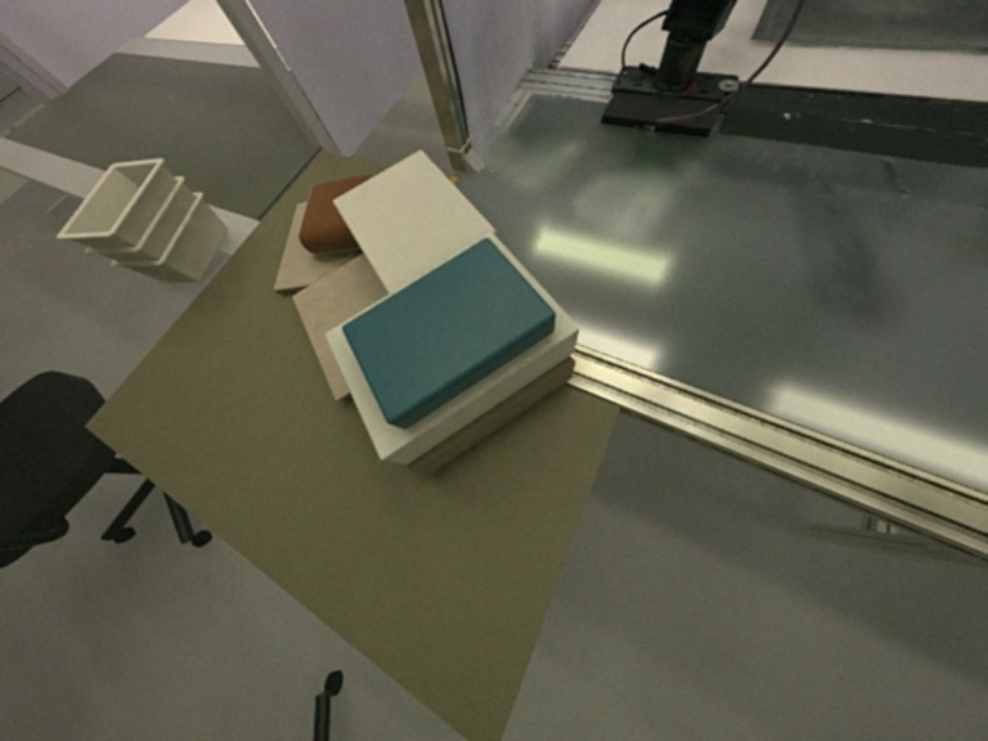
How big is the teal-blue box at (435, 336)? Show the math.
True size ≈ 16.5 cm
Endpoints: (368, 382), (524, 278)
Size in the image = √((524 − 368)² + (382 − 278)²) = 187 px
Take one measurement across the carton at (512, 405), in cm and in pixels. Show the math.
True size ≈ 21.4 cm
Endpoints: (412, 473), (576, 363)
Size in the image = √((576 − 412)² + (473 − 363)²) = 197 px
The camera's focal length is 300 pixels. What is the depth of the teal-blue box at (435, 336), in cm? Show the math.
Distance = focal length × true size ÷ size in the image = 300 × 16.5 ÷ 187 = 26.5 cm
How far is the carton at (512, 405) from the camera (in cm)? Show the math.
Distance = focal length × true size ÷ size in the image = 300 × 21.4 ÷ 197 = 32.6 cm
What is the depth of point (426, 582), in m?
0.325
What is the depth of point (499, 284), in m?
0.272
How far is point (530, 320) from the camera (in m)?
0.254
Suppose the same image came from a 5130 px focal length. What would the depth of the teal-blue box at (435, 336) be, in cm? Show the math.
Distance = focal length × true size ÷ size in the image = 5130 × 16.5 ÷ 187 = 452.6 cm
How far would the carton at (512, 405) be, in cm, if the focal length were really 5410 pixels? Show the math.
Distance = focal length × true size ÷ size in the image = 5410 × 21.4 ÷ 197 = 587.7 cm
